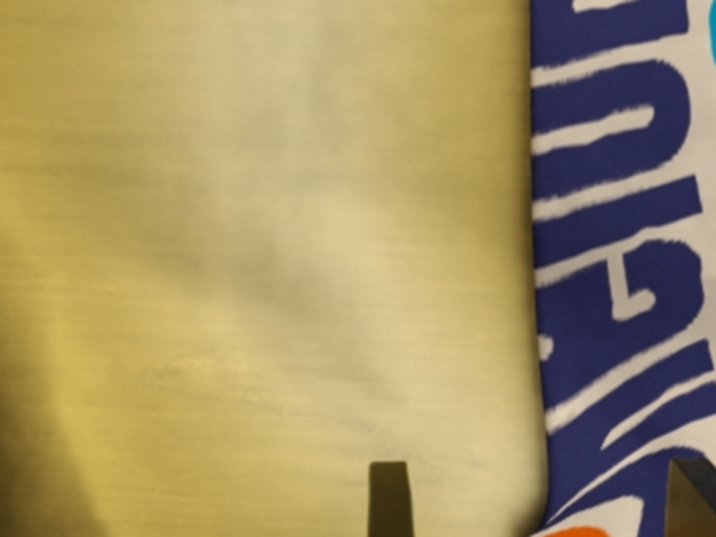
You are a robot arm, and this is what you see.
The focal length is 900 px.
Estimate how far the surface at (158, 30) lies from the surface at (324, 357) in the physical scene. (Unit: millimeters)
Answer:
79 mm.
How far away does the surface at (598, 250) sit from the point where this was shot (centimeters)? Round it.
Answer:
19 cm.
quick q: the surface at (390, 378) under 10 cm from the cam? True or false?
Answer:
False.
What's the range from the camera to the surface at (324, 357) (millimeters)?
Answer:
204 mm.
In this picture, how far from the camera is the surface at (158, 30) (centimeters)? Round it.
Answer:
19 cm.
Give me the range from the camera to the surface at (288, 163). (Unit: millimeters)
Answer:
197 mm.
